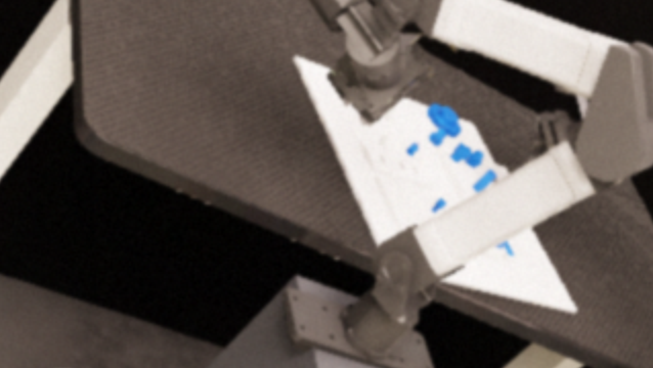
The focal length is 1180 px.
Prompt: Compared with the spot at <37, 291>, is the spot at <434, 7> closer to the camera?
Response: yep

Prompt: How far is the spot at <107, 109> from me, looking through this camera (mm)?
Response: about 1298 millimetres

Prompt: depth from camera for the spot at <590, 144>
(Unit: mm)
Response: about 1089 millimetres

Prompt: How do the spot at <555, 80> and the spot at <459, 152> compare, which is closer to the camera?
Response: the spot at <555, 80>

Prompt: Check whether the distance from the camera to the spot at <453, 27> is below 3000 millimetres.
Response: yep

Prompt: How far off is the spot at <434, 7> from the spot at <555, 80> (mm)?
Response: about 143 millimetres

